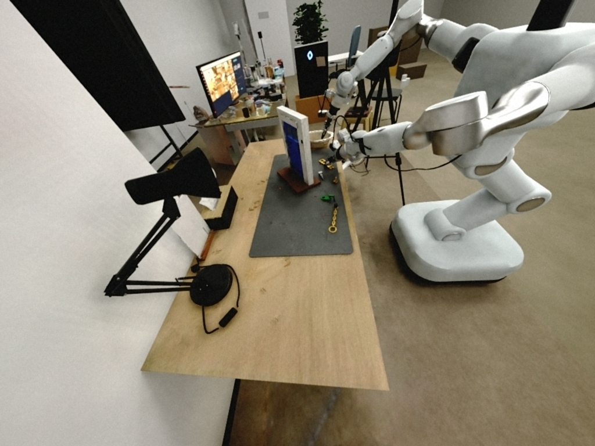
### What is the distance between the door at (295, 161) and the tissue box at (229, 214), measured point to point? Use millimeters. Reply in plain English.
The segment joining the door at (295, 161) and the tissue box at (229, 214) has a length of 438 mm.

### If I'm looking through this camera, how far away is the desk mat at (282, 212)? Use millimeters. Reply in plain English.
From where the picture was taken, the desk mat at (282, 212) is about 812 mm away.

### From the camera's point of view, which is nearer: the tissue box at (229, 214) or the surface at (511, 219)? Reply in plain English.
Between the tissue box at (229, 214) and the surface at (511, 219), the lens is nearest to the tissue box at (229, 214).

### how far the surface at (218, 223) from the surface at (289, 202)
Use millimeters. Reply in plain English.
Taking depth into account, the surface at (218, 223) and the surface at (289, 202) are 337 mm apart.

